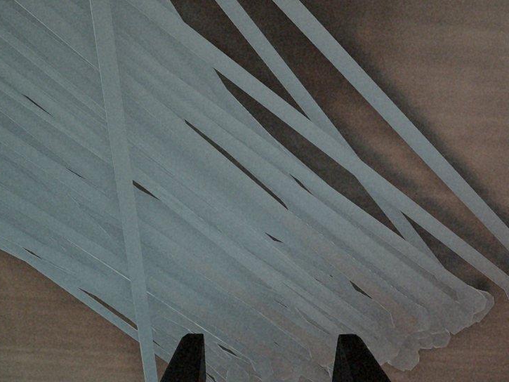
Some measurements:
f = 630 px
| forward distance from fingertips along the approach axis to the thin flat strip located at (321,352) | 1.4 cm |
| forward distance from fingertips along the approach axis to the point at (81,52) | 1.6 cm |
| forward distance from fingertips along the approach axis to the point at (248,324) | 2.0 cm |
| forward distance from fingertips along the approach axis to the point at (95,45) | 1.8 cm |
| the thin flat strip located at (321,352) lateral side vs the fingertips | Right |
| the point at (81,52) offset left or right of the fingertips | 2.8 cm left |
| required lateral move for the point at (95,45) | Left |
| the point at (248,324) sideways distance from gripper | 0.3 cm left |
